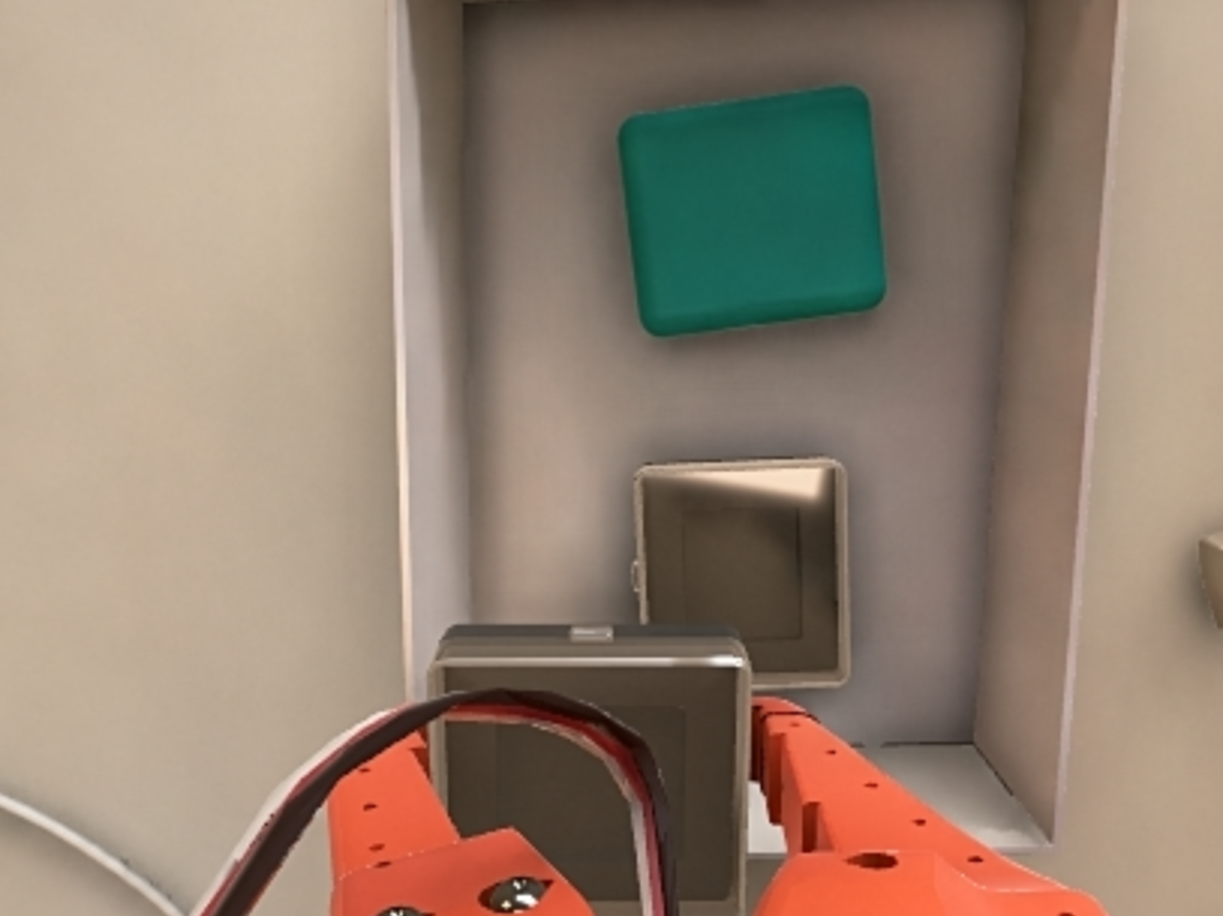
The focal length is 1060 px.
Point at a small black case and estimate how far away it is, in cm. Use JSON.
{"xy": [722, 560], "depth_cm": 20.8}
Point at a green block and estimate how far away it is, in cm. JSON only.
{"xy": [776, 223], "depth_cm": 19.9}
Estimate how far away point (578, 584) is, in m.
0.226
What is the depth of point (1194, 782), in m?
0.231
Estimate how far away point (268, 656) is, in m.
0.234
